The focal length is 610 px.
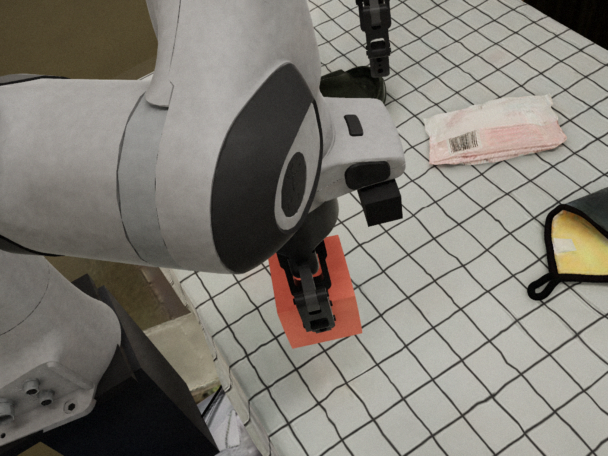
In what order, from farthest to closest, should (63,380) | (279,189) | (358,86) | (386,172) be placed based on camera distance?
(358,86), (63,380), (386,172), (279,189)

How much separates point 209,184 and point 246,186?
16 millimetres

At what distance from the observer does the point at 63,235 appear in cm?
29.6

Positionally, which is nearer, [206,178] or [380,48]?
[206,178]

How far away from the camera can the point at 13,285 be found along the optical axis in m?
0.562

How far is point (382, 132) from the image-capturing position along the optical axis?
412 millimetres

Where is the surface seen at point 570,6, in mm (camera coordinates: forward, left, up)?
(1251, -551, 458)

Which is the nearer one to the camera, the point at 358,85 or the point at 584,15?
the point at 358,85

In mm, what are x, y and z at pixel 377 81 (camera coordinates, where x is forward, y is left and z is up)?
(897, -108, 217)

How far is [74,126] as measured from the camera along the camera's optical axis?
0.282 m

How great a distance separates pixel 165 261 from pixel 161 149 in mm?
58

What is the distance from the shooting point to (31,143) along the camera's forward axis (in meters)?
0.285

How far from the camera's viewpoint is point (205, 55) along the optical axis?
10.87 inches

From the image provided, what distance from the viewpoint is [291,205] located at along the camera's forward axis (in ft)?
0.981

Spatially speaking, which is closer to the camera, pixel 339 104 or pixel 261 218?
pixel 261 218

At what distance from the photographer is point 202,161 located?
10.27 inches

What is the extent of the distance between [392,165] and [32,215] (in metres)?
0.223

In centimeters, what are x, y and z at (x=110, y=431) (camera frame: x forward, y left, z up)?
(76.5, 24.5, -25.7)

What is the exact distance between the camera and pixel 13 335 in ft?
1.937

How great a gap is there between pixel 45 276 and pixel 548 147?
0.625m

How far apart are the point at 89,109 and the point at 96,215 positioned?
5.0 cm

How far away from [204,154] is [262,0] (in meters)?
0.085

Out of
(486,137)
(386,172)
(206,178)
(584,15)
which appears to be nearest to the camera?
(206,178)
